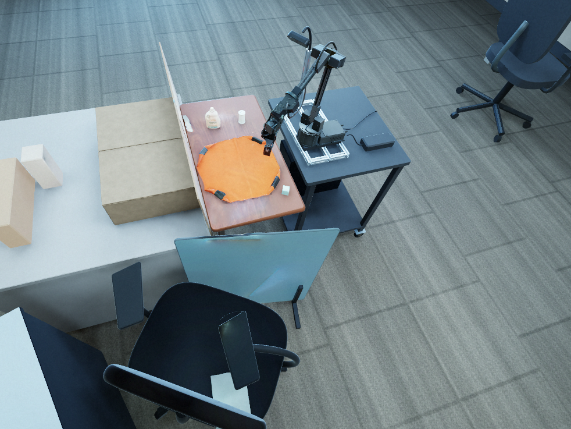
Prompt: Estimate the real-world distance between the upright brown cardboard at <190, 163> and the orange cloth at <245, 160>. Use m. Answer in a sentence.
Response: The estimated distance from the orange cloth at <245, 160> to the upright brown cardboard at <190, 163> is 0.29 meters.

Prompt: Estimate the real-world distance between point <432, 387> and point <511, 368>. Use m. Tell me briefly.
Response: The estimated distance from point <511, 368> to point <432, 387> is 0.45 meters.

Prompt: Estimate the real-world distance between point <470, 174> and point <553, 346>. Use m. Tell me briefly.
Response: The estimated distance from point <553, 346> to point <470, 174> is 1.18 meters.

